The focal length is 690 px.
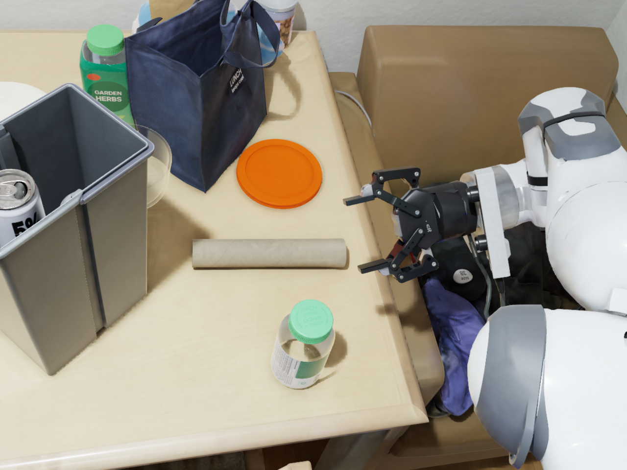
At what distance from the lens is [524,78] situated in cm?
148.4

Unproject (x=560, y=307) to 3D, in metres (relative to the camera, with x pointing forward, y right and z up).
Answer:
(1.616, 0.581, -0.170)

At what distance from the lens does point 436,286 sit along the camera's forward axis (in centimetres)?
139.6

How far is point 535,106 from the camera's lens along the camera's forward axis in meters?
0.81

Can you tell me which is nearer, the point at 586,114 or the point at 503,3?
the point at 586,114

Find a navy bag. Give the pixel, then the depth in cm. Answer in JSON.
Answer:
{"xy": [198, 90], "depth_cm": 104.5}

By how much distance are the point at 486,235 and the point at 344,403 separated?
0.36 m

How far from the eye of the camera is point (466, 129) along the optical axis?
1.52 m

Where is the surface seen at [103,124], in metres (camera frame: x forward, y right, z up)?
(0.834, -0.255, 0.134)

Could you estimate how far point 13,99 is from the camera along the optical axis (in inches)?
42.38

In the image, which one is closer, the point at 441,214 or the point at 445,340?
the point at 441,214

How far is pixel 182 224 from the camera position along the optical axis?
3.829 ft

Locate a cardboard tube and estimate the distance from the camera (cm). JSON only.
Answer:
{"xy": [255, 257], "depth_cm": 110.7}

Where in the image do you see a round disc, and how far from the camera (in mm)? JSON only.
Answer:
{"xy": [298, 175], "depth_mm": 1255}

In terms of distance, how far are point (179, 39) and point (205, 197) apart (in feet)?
0.89

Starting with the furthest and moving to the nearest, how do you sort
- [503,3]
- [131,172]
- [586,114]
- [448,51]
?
1. [503,3]
2. [448,51]
3. [131,172]
4. [586,114]

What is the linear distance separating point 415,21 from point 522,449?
129.1 cm

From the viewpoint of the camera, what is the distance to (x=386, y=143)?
149.6 centimetres

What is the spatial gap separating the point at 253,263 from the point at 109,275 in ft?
0.84

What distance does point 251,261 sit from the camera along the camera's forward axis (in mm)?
1110
